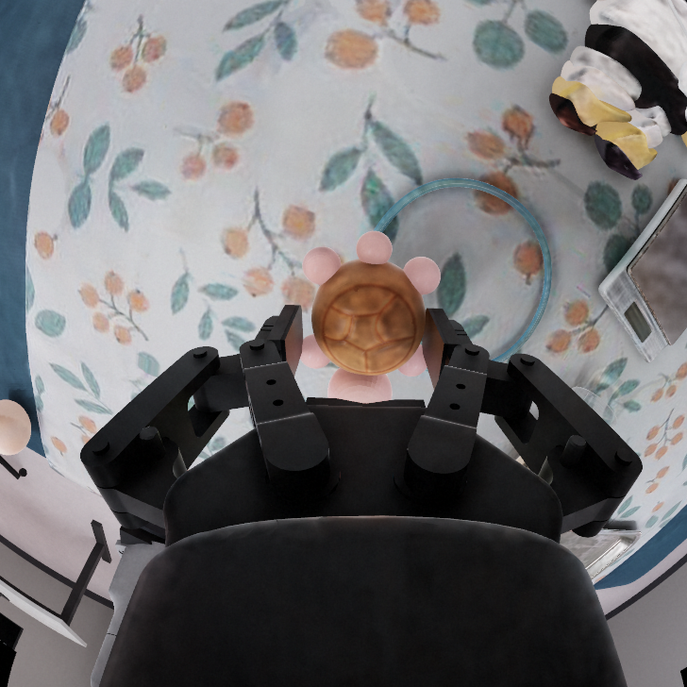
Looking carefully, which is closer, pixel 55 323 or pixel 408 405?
pixel 408 405

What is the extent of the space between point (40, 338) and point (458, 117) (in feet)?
1.252

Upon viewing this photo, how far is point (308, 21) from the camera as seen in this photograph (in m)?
0.150

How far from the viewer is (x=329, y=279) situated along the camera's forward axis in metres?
0.143

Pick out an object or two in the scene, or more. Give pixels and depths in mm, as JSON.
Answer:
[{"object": "kitchen scale", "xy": [633, 291], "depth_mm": 203}, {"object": "blue ring", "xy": [469, 184], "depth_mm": 188}, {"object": "toy turtle", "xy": [358, 340], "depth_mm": 140}]

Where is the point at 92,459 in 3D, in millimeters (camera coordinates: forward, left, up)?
(66, 58, -26)

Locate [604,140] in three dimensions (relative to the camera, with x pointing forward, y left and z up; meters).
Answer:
(0.147, -0.152, 0.120)

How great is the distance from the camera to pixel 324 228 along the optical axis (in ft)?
0.687

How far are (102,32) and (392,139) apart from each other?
0.738ft

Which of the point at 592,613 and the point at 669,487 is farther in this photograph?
the point at 669,487

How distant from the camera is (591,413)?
80 millimetres

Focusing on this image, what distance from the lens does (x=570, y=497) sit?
0.065 meters

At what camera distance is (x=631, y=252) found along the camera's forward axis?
0.634ft

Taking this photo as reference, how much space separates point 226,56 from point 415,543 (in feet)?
0.804

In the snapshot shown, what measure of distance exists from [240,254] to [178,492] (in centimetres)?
18.1

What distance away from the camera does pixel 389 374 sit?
25.3cm

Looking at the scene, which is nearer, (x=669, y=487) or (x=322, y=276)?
(x=322, y=276)

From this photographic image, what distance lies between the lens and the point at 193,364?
104 mm
